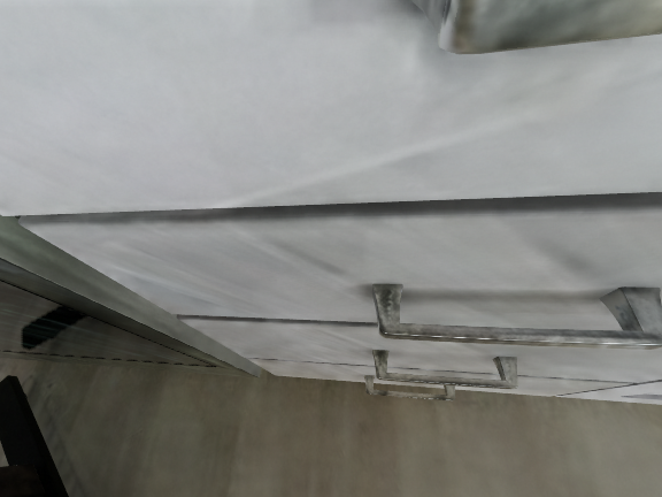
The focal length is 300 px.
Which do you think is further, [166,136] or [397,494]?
[397,494]

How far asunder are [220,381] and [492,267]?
0.775 metres

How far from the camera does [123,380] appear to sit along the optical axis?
76.5 centimetres

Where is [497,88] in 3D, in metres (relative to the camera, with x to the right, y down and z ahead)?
(0.041, -0.040, 0.080)

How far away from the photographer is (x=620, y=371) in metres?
0.367

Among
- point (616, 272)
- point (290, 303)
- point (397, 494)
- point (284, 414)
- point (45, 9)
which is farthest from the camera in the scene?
point (284, 414)

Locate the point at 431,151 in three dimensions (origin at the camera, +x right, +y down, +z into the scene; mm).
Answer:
(30, -31, 98)

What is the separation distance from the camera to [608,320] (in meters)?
0.227

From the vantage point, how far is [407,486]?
635 millimetres

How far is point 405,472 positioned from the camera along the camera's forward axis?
0.646 m

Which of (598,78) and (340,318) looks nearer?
(598,78)

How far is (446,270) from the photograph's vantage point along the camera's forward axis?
171 millimetres

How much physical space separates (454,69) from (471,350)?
12.22 inches

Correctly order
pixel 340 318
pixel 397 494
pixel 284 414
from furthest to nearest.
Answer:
pixel 284 414 → pixel 397 494 → pixel 340 318

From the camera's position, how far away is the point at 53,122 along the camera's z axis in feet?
0.287

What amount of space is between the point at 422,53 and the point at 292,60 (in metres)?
0.031

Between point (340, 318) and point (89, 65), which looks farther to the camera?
point (340, 318)

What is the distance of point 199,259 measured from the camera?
0.170 m

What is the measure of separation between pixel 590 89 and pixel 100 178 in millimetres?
159

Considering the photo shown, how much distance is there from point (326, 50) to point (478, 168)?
0.206 ft

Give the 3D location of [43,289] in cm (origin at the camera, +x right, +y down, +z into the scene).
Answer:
(-21.4, 3.0, 19.8)

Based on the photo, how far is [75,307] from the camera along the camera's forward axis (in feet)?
0.772
